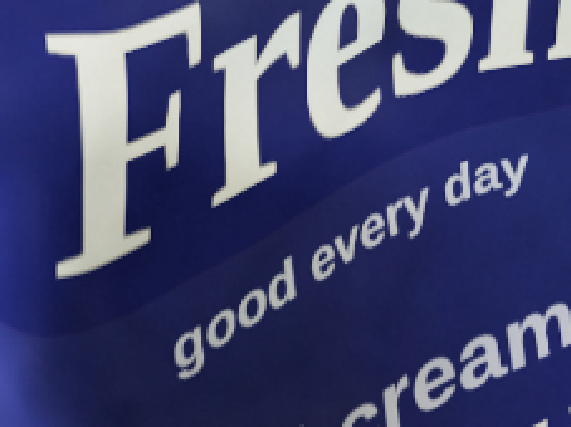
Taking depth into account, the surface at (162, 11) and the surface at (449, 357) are 3.5 centimetres apart.
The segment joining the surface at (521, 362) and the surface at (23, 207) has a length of 4.0 centimetres.
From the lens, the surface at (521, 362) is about 10.3 centimetres away.
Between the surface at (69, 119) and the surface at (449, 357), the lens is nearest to the surface at (69, 119).
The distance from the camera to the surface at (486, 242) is 9.8 centimetres.
